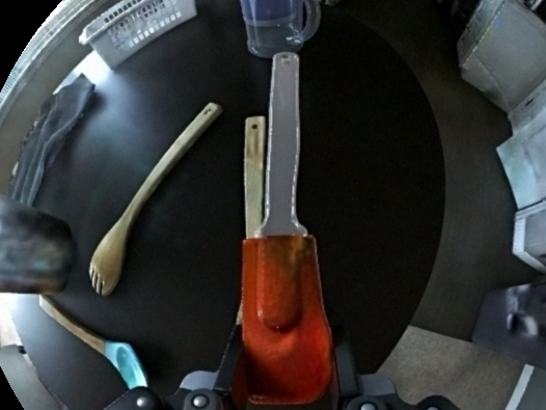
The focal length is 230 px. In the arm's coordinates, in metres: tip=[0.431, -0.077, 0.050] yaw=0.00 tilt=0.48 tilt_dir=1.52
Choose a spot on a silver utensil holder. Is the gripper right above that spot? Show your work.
Silver utensil holder: at (50, 236)
Going straight down, the gripper lands at: (294, 304)
Gap right in the picture ~ -0.345 m
Gap up in the picture ~ 0.056 m
Picture right, in the arm's axes = (cos(yaw), sin(yaw)) = (cos(0.00), sin(0.00)) = (1.000, 0.000)
Picture up, in the arm's axes = (-sin(yaw), cos(yaw)) = (0.000, 1.000)
Move = gap right * picture right + gap up * picture up = -0.345 * (1.000, 0.000) + 0.056 * (0.000, 1.000) = (-0.345, 0.056) m
Target = tip + move = (0.431, -0.077) + (-0.345, 0.056) = (0.086, -0.021) m
Distance to move = sqrt((-0.345)**2 + 0.056**2) = 0.350 m
Lined up (within 0.02 m)? 0.350 >= 0.02, so no
